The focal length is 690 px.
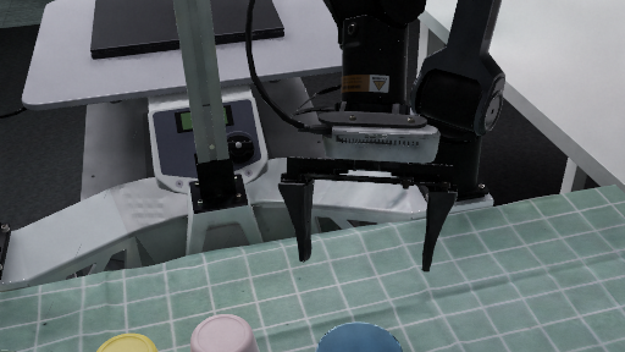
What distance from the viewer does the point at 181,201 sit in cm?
96.6

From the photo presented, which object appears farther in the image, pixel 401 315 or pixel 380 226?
pixel 380 226

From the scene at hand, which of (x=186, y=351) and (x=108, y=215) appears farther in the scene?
(x=108, y=215)

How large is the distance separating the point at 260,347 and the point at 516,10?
97.5 centimetres

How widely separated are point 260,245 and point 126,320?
0.183m

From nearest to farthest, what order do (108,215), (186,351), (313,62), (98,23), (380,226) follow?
(186,351) < (380,226) < (108,215) < (313,62) < (98,23)

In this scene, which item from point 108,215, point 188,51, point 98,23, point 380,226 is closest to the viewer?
point 188,51

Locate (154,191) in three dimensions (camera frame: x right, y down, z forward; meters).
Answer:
(-0.229, 0.022, 0.993)

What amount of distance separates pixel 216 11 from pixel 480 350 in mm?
780

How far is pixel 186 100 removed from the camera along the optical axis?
3.429 ft

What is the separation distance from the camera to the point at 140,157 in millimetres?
1133

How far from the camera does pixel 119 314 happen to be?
0.754 metres

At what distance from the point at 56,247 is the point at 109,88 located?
283 mm

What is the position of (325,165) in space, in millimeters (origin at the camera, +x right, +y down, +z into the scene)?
(11, -9, 586)

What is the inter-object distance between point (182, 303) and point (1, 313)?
19.9 cm

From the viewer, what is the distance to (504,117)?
246.7 cm

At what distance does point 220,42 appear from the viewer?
1149 millimetres

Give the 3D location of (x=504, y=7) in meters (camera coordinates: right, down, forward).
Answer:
(0.394, -0.344, 1.405)

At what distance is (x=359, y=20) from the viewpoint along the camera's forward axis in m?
0.569

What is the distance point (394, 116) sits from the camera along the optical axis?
523mm

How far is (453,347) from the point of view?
700 mm

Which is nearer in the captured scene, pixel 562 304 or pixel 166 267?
pixel 562 304

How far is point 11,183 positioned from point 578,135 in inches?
72.13
